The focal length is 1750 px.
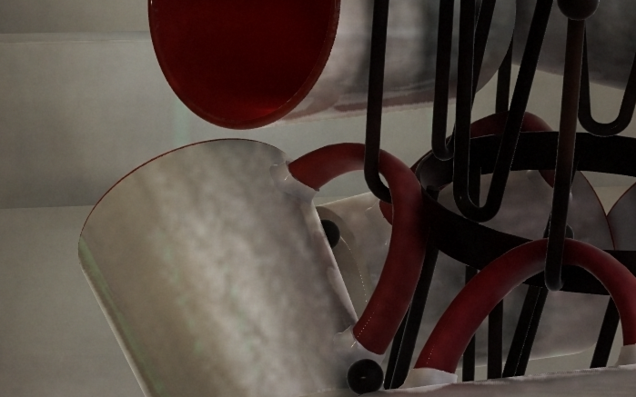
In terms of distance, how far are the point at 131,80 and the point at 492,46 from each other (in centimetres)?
44.3

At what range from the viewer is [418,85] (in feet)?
2.036

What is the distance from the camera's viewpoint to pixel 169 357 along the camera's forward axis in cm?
58.3

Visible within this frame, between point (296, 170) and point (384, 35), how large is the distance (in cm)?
6.6

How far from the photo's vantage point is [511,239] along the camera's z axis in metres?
0.559

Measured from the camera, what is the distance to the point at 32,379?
866mm

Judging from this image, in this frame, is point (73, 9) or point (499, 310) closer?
point (499, 310)

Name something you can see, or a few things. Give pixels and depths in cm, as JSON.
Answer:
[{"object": "black mug tree", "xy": [483, 151], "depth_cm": 66.0}]

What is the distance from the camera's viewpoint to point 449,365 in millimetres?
563

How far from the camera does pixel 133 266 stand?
23.72 inches

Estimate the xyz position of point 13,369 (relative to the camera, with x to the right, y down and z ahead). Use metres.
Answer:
(-0.153, 0.086, 0.875)

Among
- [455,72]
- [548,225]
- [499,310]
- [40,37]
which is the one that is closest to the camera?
[499,310]

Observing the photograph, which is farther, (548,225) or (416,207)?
(548,225)

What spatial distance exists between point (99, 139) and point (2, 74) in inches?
2.84

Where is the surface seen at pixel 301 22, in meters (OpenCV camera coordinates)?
(-0.006, -0.067, 0.665)

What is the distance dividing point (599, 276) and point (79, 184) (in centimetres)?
58.7

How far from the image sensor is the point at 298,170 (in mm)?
617

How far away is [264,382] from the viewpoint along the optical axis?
56.3cm
